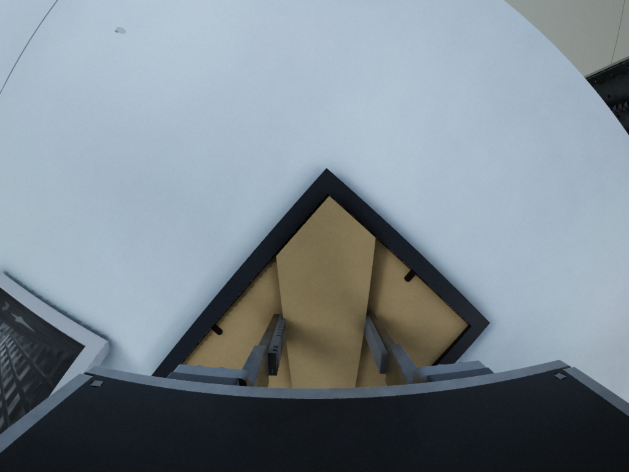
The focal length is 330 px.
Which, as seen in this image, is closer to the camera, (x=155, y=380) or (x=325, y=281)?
(x=155, y=380)

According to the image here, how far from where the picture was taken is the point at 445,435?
0.195 ft

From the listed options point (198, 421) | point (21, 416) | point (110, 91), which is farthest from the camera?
point (110, 91)

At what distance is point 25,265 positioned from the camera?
0.206m

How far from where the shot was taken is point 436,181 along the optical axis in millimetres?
201

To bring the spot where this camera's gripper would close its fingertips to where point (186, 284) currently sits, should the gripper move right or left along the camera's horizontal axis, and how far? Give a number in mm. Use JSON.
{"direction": "left", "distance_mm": 93}

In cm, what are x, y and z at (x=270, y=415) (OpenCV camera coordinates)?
(-1.1, 4.4, 7.0)

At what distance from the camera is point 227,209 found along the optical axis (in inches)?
7.98

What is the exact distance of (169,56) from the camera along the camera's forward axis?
0.636ft

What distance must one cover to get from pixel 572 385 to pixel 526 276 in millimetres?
162

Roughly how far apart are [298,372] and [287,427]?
0.133m

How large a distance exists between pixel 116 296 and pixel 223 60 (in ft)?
0.609

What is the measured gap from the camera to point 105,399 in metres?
0.068

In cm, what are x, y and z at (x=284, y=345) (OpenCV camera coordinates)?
(-1.9, 6.9, 19.7)

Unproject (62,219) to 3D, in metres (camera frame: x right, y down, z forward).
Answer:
(-0.199, -0.013, 0.203)

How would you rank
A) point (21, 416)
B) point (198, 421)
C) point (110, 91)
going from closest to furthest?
point (198, 421)
point (21, 416)
point (110, 91)

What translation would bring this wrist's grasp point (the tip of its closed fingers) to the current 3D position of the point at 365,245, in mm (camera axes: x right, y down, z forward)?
(23, -49, -12)

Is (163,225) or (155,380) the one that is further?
(163,225)

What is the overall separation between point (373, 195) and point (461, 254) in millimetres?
73

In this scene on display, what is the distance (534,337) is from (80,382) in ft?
0.932

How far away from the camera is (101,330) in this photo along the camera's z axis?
21.0cm

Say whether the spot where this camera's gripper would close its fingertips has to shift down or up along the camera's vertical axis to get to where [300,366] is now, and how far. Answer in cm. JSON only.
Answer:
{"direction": "down", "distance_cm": 2.8}

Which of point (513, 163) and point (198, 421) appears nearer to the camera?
point (198, 421)

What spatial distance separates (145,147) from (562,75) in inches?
13.15

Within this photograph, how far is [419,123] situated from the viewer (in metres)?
0.198

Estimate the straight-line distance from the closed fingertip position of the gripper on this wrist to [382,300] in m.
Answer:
0.039

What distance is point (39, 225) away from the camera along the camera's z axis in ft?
0.667
